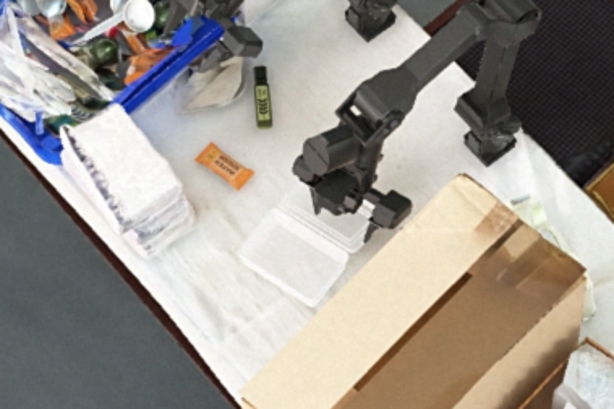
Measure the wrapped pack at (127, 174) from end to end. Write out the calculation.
Real span: about 18.6 cm
Edges: (93, 116), (153, 217)
Span in the image = sqrt((153 - 93)^2 + (217 - 116)^2) = 117 px
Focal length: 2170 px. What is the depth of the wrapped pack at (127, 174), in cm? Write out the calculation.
Depth = focal length * real span / span in the image = 2170 * 18.6 / 117 = 345.0 cm
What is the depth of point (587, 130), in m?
3.909
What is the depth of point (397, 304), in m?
3.087
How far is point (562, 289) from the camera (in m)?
3.107
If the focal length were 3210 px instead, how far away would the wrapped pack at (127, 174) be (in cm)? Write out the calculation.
Depth = focal length * real span / span in the image = 3210 * 18.6 / 117 = 510.3 cm
